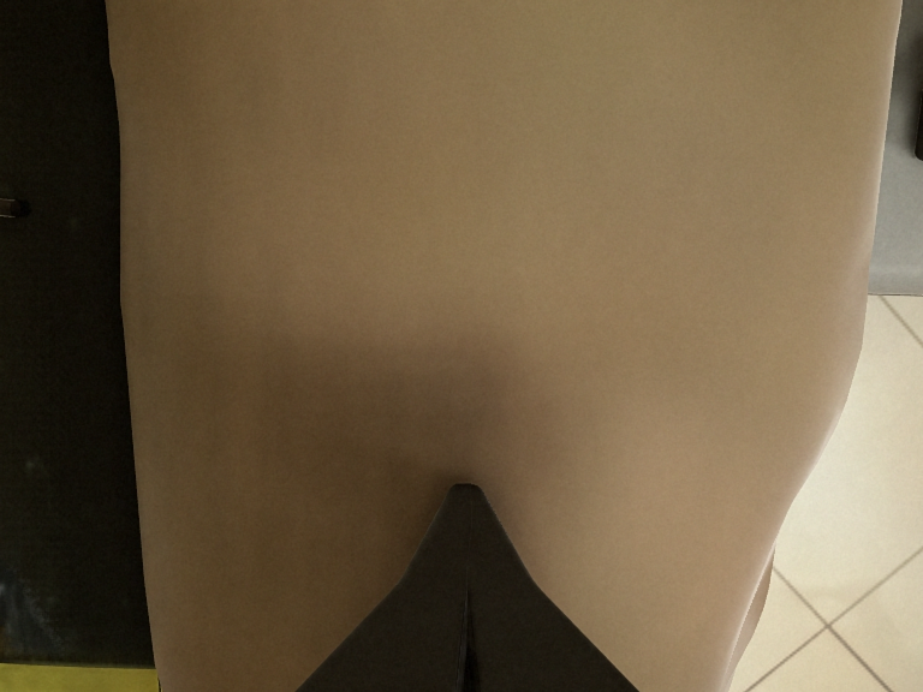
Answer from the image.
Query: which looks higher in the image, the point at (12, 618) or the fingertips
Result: The fingertips.
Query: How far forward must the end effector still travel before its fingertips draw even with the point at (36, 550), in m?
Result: 0.057 metres.
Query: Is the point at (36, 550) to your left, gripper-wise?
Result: Yep.
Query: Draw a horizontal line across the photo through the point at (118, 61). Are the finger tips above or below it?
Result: Below.
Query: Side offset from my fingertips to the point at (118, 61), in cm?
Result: Left 7.7 centimetres.
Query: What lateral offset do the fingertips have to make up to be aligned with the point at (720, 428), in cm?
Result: Right 4.5 centimetres.
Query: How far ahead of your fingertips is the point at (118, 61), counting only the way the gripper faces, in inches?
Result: 3.2 inches.
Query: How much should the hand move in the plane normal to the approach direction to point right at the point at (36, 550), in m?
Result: Left 0.120 metres, down 0.067 metres.
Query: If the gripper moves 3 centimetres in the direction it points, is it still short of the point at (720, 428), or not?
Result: Nope.
